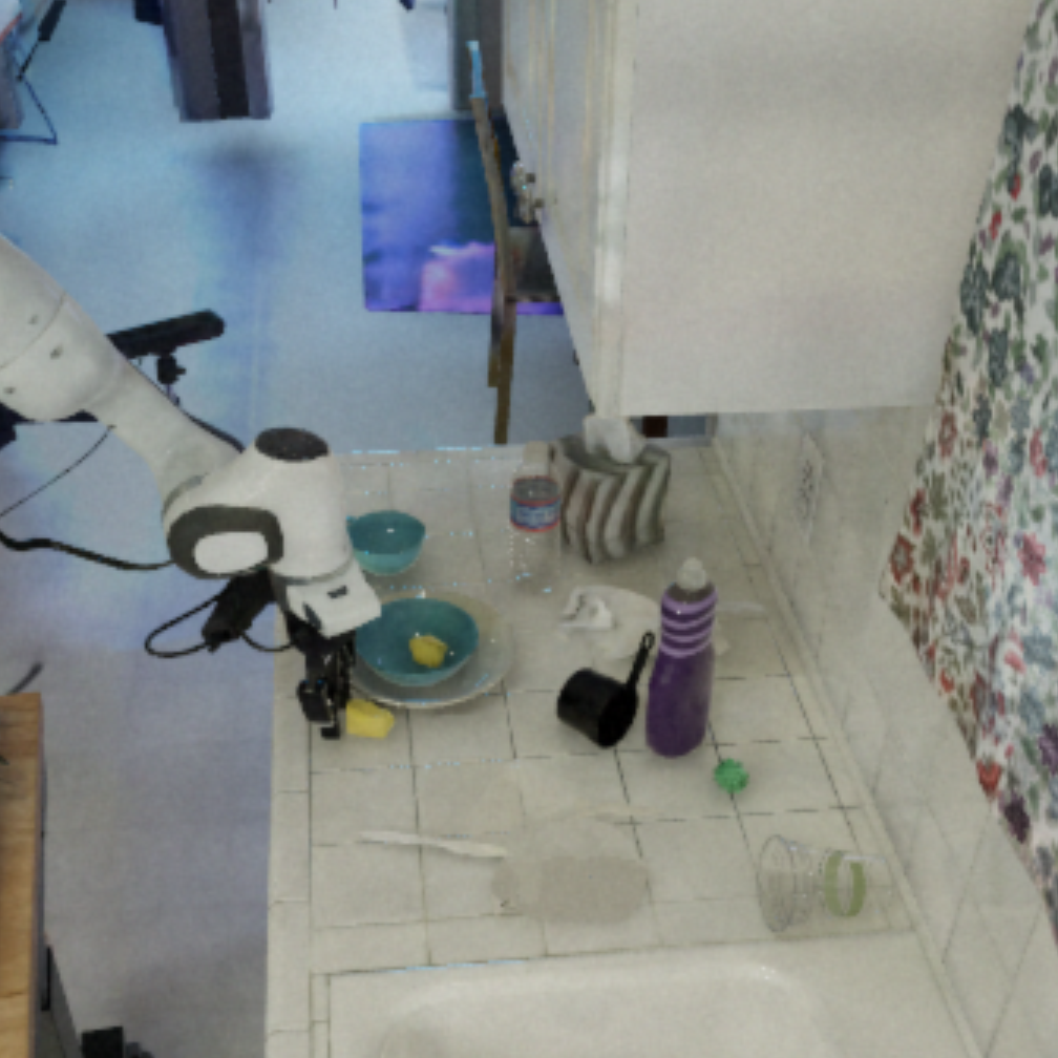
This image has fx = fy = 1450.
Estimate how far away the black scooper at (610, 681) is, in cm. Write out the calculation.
Physical size ≈ 6.9 cm
Endpoints: (582, 667), (639, 695)
Apparent size = √((639 − 582)² + (695 − 667)²) = 64 px
Distance from the camera = focal length × physical size / apparent size = 1450 × 6.9 / 64 = 156.3 cm
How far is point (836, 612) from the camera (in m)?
1.600
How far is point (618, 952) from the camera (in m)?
1.381
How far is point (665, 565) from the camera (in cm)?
186.5
